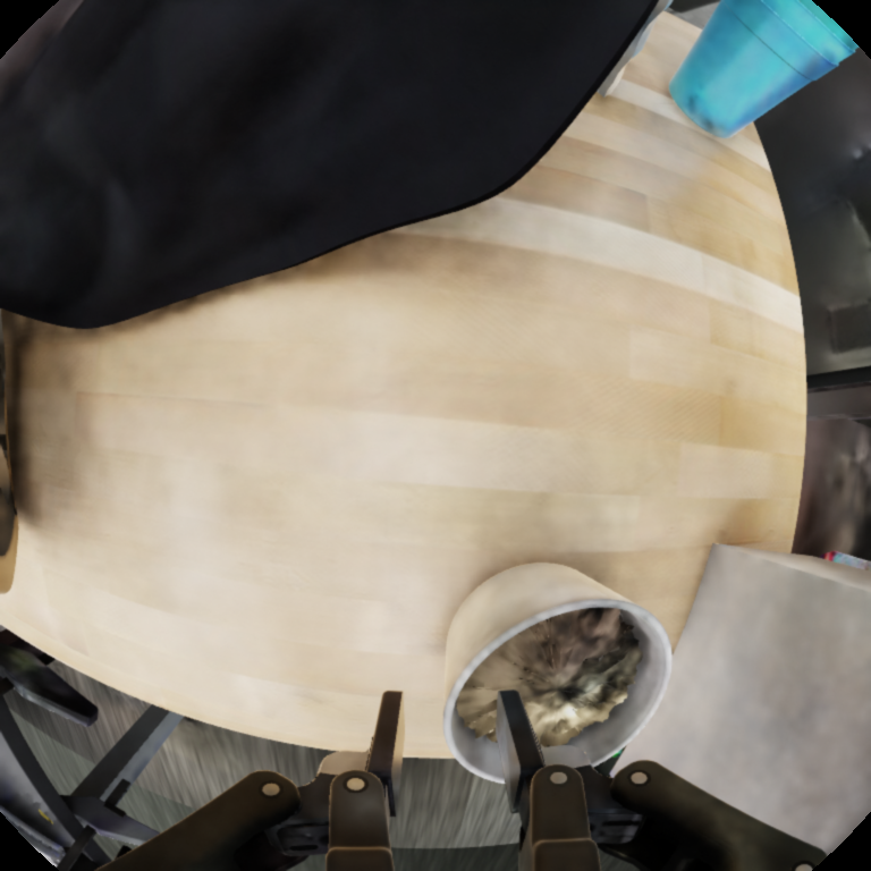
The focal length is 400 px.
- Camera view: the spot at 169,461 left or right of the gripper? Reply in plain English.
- Left, that's it.
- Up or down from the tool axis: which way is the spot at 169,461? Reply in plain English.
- The gripper should go up.
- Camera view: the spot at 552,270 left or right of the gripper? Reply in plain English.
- Right, that's it.
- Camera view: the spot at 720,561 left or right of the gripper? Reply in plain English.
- Right, that's it.
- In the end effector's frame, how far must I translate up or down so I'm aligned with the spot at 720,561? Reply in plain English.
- Shift 0.027 m up.
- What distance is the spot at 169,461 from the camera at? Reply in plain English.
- Its depth is about 0.151 m.
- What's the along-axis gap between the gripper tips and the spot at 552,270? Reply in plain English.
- 0.055 m from the fingertips.
